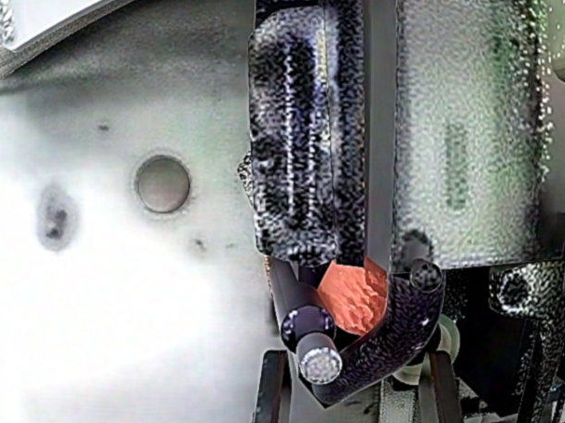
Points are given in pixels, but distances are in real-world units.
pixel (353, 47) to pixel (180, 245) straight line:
130 mm
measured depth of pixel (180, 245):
199 mm
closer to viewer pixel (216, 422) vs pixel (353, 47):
Pixel (353, 47)
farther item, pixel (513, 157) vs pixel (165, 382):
Pixel (165, 382)
